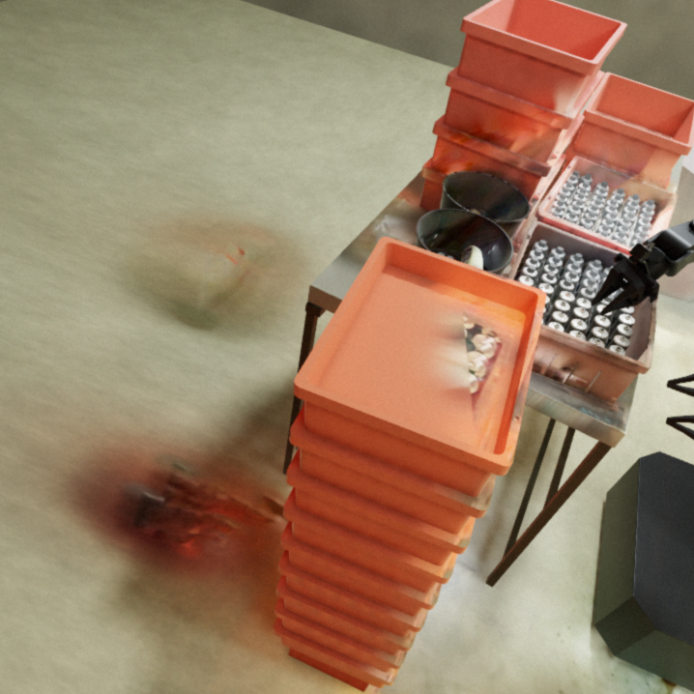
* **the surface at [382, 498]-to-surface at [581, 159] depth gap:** 3 ft
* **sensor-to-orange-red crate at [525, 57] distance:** 4 ft
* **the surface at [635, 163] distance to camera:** 6 ft
